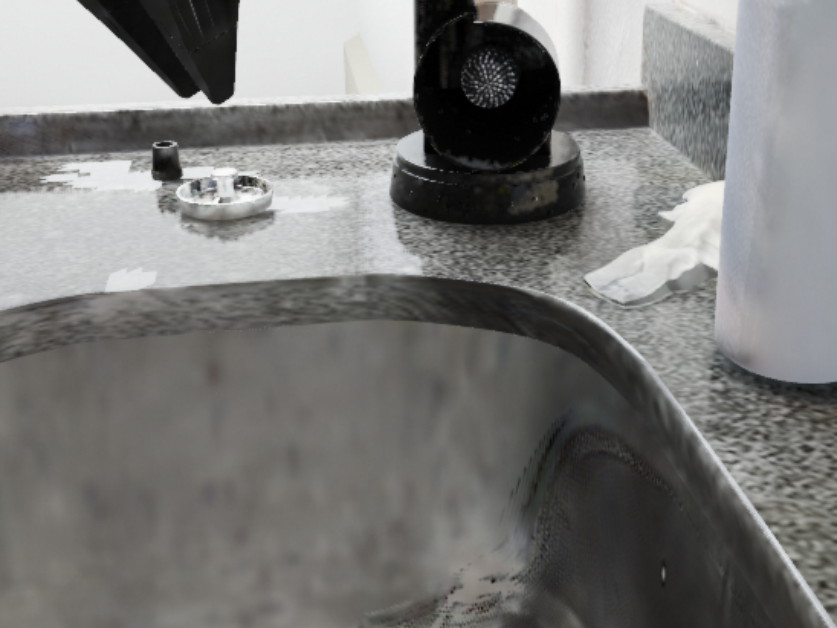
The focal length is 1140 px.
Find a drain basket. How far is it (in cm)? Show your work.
Pixel: (202, 199)
Edges: (176, 194), (273, 194)
Apparent size = 273 − 176 = 97 px
True size ≈ 4.5 cm
Distance from the camera = focal length × true size / apparent size = 1140 × 4.5 / 97 = 52.9 cm
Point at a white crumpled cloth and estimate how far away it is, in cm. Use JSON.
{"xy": [672, 265], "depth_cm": 45.1}
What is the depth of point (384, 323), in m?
0.48
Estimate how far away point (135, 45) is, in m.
0.48
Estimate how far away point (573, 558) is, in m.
0.47
